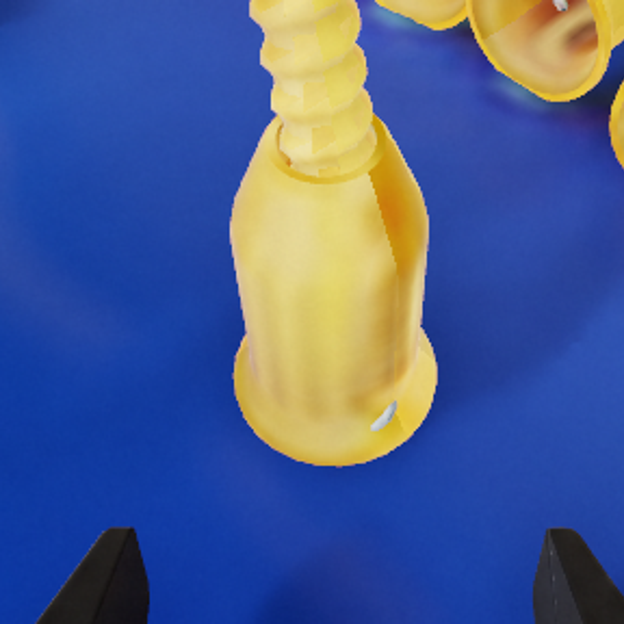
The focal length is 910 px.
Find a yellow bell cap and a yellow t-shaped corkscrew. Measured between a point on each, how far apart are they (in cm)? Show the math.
Yellow bell cap: at (341, 291), depth: about 11.3 cm
Yellow t-shaped corkscrew: at (334, 137), depth: about 10.3 cm
Offset in the image plane: about 1.7 cm
Depth offset = 11.3 - 10.3 = 1.0 cm
Total distance = sqrt(offset in the image plane^2 + depth offset^2) = sqrt(1.7^2 + 1.0^2) = 2.0 cm
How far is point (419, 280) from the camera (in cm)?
12.3
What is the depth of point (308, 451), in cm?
14.3
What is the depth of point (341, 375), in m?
0.128
